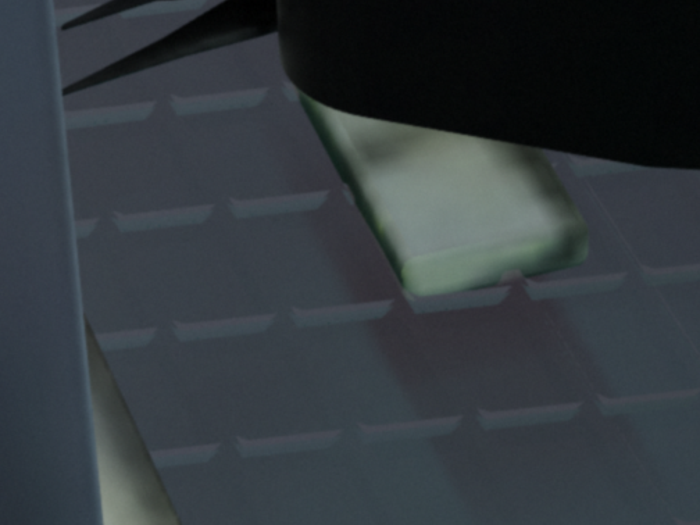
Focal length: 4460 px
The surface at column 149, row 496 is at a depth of 20.8 inches.
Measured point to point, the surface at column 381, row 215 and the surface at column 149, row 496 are 7.0 inches apart.
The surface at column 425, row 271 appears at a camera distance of 27.2 inches.
